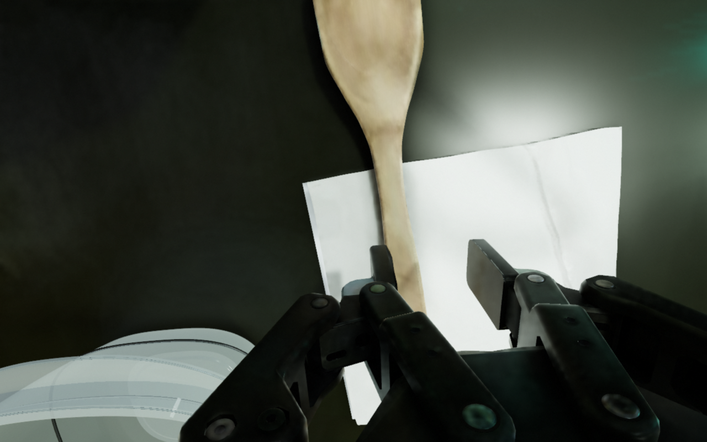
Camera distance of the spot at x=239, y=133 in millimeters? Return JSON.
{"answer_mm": 193}
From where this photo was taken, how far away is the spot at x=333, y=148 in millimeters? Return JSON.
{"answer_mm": 198}
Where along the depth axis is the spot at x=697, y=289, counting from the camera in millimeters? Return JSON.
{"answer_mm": 233}
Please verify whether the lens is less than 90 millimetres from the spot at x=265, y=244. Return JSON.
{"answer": false}
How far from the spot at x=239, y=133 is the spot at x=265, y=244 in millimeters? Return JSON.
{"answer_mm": 61}
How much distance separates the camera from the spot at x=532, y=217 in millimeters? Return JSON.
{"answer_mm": 212}
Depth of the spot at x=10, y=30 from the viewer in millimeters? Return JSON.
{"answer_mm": 175}
